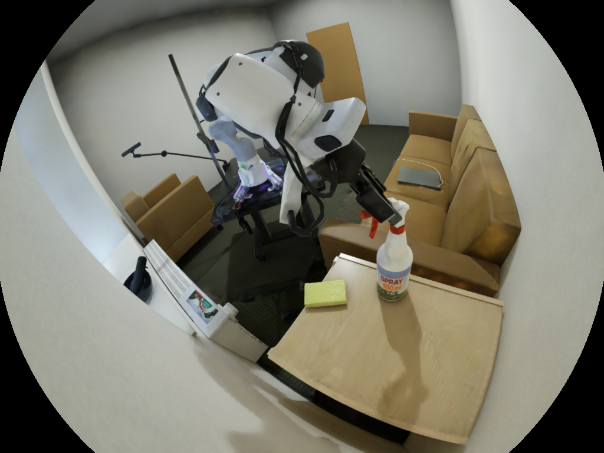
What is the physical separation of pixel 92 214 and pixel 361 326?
5.525ft

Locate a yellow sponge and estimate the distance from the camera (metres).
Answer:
[328, 291], 0.561 metres

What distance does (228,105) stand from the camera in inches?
8.22

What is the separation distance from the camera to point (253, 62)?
0.19m

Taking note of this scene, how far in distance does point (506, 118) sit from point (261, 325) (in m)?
1.78

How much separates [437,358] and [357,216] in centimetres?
155.9

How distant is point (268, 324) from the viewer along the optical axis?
4.233 feet

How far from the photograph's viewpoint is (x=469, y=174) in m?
0.74

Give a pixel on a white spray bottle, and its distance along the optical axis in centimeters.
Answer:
(394, 286), 45.5 centimeters

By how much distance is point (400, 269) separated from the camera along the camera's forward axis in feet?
1.34

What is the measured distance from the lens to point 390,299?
19.60 inches

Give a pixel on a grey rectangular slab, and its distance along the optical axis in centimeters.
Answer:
(408, 176), 131.8 centimeters

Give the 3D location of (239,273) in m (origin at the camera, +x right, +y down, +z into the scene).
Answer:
(-0.529, 0.395, 1.699)

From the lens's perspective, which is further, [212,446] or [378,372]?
[378,372]

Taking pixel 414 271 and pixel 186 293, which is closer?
pixel 414 271

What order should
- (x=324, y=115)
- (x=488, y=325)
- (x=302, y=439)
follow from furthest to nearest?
(x=488, y=325), (x=302, y=439), (x=324, y=115)

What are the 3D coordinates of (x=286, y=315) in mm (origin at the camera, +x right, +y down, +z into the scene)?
(-104, 588, 1316)

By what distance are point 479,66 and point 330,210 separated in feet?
6.07

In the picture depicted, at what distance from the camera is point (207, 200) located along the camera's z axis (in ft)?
6.46

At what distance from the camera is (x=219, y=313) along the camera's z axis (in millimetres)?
752
